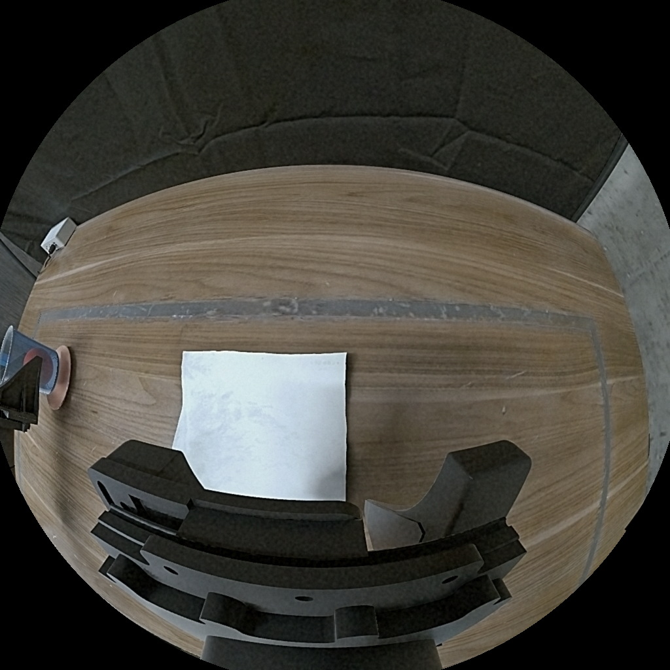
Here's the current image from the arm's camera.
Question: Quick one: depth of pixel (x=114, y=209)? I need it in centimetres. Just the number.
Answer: 32.8

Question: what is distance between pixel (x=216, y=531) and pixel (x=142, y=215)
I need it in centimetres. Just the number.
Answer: 49.5

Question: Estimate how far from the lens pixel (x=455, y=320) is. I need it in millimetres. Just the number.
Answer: 218

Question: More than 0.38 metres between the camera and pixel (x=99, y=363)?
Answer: No.

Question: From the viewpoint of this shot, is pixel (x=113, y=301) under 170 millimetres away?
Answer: No.

